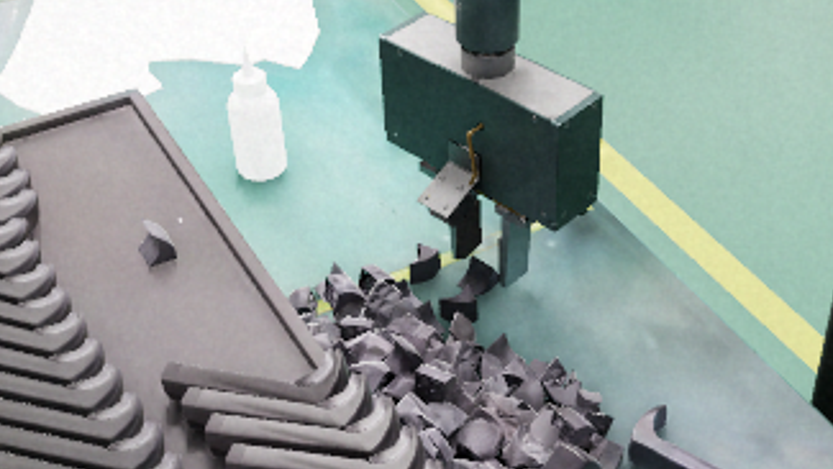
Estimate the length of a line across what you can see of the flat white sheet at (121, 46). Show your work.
Actual span ≈ 25.6 cm
Opposite edges: (18, 45), (312, 49)
Span in pixels = √((312 − 18)² + (49 − 45)²) = 294 px
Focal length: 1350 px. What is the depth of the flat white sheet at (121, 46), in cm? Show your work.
Depth = focal length × actual span / span in pixels = 1350 × 25.6 / 294 = 117.6 cm
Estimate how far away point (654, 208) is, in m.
2.263
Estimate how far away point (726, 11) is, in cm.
275.5
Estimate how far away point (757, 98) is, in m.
2.517
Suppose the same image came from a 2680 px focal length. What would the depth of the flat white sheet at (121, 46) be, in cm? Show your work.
Depth = focal length × actual span / span in pixels = 2680 × 25.6 / 294 = 233.4 cm
